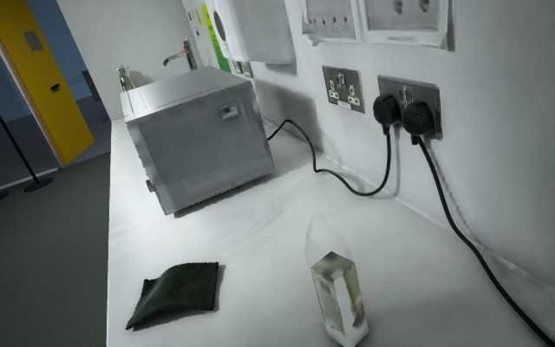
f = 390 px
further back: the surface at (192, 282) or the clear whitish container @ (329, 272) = the surface at (192, 282)
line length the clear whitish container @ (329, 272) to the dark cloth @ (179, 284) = 32 centimetres
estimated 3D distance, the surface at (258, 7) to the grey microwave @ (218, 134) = 31 centimetres
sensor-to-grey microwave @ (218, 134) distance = 90 centimetres
